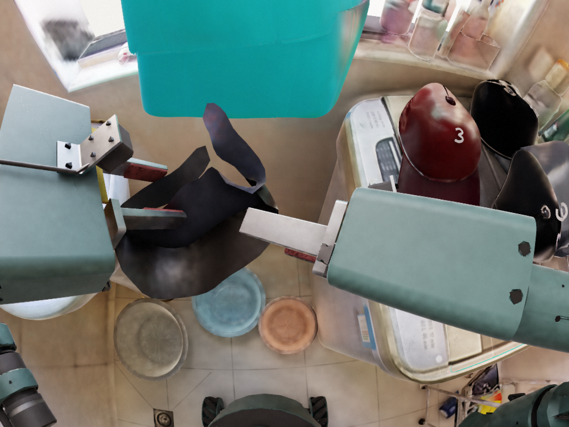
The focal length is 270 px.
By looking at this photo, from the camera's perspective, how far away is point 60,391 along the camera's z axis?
0.588m

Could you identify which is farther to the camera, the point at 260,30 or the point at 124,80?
the point at 124,80

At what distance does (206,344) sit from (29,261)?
1.111 metres

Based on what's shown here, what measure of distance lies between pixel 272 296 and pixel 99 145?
1069mm

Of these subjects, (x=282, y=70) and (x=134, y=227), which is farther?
(x=282, y=70)

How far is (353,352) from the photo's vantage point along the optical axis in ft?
1.751

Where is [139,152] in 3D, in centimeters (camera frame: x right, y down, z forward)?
(-35.7, -15.0, 59.8)

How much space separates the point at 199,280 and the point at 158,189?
0.093 m

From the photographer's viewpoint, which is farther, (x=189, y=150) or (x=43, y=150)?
(x=189, y=150)

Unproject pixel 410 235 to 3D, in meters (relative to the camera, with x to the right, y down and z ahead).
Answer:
(0.044, 0.008, 0.089)

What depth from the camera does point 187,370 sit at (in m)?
0.985

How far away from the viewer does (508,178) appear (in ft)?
1.070

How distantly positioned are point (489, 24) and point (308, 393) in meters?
1.336

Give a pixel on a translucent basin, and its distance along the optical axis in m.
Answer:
[139, 349], 0.999 m

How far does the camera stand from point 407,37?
41.1 cm

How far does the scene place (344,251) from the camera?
0.099 metres

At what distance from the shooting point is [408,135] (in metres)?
0.375

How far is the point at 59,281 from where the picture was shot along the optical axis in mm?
104

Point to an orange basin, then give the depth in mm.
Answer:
[287,314], 1092 mm
